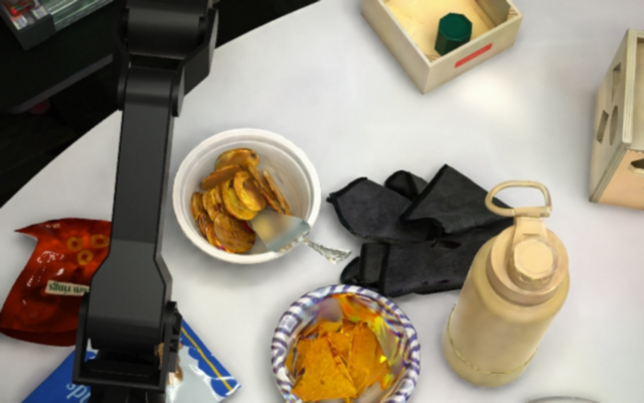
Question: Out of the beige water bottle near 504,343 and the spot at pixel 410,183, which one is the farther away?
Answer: the spot at pixel 410,183

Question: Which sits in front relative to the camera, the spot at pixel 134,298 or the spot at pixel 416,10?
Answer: the spot at pixel 134,298

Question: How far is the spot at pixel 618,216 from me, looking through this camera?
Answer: 1.41 m

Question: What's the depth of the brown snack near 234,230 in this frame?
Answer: 1.35 m

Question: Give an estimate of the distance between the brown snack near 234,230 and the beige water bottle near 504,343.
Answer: 0.33 m

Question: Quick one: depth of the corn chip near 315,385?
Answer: 1.26 m

